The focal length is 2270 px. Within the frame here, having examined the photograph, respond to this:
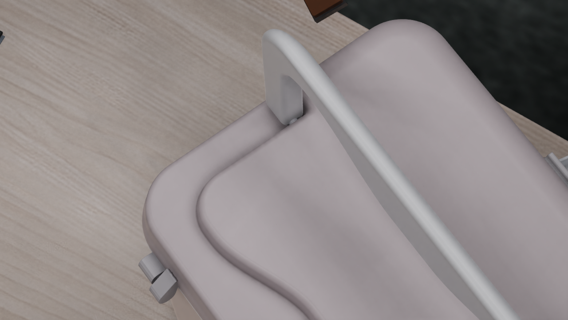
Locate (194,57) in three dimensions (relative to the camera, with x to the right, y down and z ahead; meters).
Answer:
(-0.046, -0.052, 1.149)

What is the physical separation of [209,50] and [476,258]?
10.38 inches

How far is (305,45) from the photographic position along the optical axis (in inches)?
45.25

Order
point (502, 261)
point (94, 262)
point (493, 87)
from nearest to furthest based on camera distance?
1. point (502, 261)
2. point (94, 262)
3. point (493, 87)

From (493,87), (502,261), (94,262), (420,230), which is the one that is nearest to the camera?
(420,230)

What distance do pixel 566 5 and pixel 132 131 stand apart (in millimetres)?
785

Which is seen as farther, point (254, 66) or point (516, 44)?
point (516, 44)

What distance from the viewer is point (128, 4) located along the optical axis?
116.3 centimetres

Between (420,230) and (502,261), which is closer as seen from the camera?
(420,230)

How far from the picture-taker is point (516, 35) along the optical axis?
72.46 inches

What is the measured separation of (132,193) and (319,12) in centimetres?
17.4

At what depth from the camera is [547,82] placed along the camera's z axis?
182.2 cm

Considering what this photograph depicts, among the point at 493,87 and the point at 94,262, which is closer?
the point at 94,262

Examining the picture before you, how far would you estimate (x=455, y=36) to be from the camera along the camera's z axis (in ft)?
6.04

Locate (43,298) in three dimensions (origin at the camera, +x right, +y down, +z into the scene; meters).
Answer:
(-0.117, 0.067, 1.102)

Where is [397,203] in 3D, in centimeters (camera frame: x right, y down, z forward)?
(4.4, 1.7, 87.9)

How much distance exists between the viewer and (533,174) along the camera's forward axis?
3.105ft

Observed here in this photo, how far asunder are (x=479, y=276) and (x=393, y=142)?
11.4 centimetres

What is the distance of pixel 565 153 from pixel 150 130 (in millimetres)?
207

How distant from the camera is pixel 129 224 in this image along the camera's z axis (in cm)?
111.5

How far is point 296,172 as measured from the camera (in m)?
0.95

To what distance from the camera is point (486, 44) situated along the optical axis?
1838mm

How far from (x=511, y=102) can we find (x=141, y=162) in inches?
28.96
